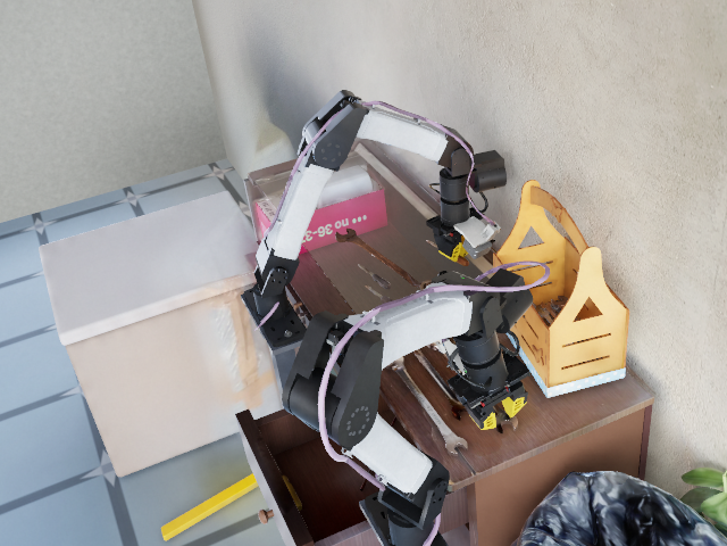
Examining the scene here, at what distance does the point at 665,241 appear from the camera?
1306 millimetres

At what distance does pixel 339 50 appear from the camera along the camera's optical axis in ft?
7.96

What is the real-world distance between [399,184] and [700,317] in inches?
37.26

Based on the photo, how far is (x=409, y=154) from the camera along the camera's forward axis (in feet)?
7.14

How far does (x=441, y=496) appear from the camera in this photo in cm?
114.3

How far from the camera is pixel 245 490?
8.802 ft

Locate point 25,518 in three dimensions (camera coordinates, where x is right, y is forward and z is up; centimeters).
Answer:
(-106.4, 271.5, -77.1)

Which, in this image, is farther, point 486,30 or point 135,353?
point 135,353

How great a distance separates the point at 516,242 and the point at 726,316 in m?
0.41

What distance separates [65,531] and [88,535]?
79mm

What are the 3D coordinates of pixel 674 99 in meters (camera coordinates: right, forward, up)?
(0.436, 1.185, 0.243)

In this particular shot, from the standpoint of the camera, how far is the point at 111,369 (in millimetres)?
2585

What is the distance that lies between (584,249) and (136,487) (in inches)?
77.49

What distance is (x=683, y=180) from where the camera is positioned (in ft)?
4.01

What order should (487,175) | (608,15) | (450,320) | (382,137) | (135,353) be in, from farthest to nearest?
1. (135,353)
2. (487,175)
3. (382,137)
4. (608,15)
5. (450,320)

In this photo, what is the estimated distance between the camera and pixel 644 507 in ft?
4.29

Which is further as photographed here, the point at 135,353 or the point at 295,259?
the point at 135,353

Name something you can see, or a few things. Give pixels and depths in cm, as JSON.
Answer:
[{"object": "green plant", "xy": [710, 499], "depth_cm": 132.0}, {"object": "orange wooden crate", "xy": [550, 357], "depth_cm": 137.7}, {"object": "long rusty spanner", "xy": [350, 234], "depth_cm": 189.3}, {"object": "yellow bar", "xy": [167, 530], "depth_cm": 257.5}, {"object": "long combination spanner", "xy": [457, 405], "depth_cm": 141.9}]
